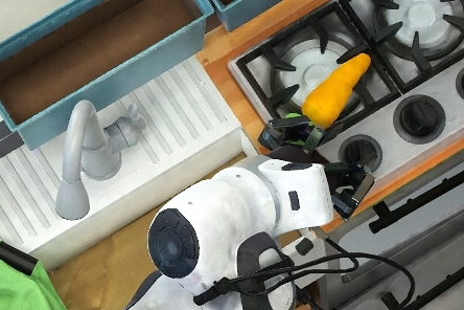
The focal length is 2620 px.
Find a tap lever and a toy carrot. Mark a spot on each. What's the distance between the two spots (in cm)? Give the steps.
Tap lever: pixel (131, 128), depth ≈ 297.0 cm
Toy carrot: pixel (340, 81), depth ≈ 296.1 cm
Offset in the image plane ≈ 24.2 cm
Depth offset = 297.0 - 296.1 = 0.9 cm
Total distance = √(offset in the image plane² + depth offset²) = √(24.2² + 0.9²) = 24.2 cm
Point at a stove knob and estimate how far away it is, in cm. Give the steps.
Location: (423, 113)
Edges: (399, 118), (438, 118)
Size in pixels = 438 - 399 = 39 px
Real size ≈ 4.5 cm
Depth = focal length · real size / size in pixels = 2620 · 4.5 / 39 = 302.3 cm
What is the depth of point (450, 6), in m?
3.026
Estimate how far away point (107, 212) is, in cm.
303.2
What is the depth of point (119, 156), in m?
3.014
